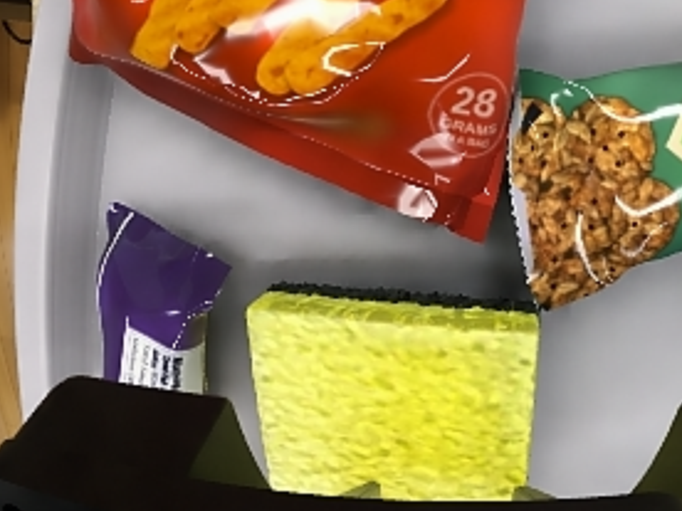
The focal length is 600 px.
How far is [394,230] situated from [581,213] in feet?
0.157

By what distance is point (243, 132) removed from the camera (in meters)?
0.123

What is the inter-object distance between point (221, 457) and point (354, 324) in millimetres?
86

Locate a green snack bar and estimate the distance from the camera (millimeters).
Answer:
(601, 203), 120 millimeters

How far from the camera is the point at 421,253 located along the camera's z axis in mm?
152

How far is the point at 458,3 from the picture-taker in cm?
10.1

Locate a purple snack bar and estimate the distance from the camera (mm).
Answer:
[142, 280], 147 mm

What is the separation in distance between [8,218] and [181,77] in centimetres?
112.4

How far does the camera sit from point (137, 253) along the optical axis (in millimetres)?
151

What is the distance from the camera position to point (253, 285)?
16.3 centimetres

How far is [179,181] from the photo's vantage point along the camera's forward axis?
0.517 feet

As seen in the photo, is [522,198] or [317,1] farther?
[522,198]

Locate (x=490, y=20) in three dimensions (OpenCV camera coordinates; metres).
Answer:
(0.027, -0.044, 0.102)

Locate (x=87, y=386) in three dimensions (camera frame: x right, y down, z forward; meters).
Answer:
(-0.026, 0.014, 0.056)

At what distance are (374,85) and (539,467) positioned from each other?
125 millimetres

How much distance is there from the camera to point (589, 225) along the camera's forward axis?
0.124 meters

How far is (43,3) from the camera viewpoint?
0.134 m
